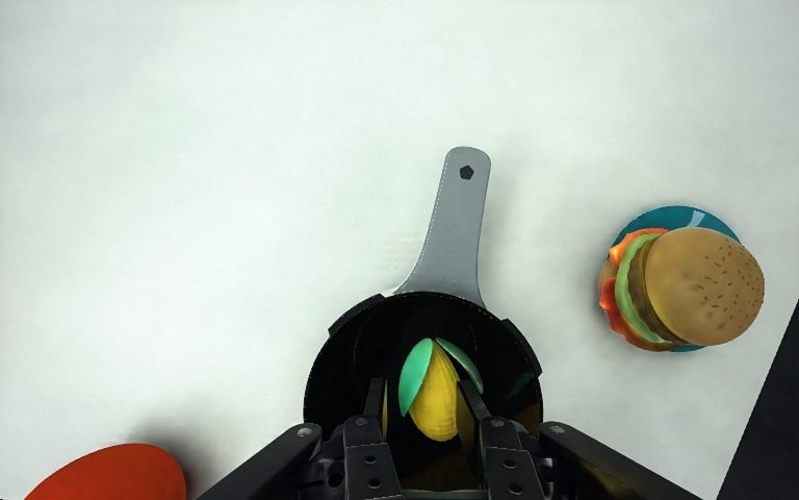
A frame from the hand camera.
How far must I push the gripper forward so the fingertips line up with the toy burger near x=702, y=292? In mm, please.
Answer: about 10 mm
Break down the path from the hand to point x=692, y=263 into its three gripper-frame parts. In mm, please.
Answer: right by 143 mm / up by 67 mm / forward by 13 mm
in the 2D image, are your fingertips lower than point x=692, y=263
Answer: yes
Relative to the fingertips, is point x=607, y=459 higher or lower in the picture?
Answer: lower
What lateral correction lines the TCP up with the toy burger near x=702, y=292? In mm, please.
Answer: right by 146 mm
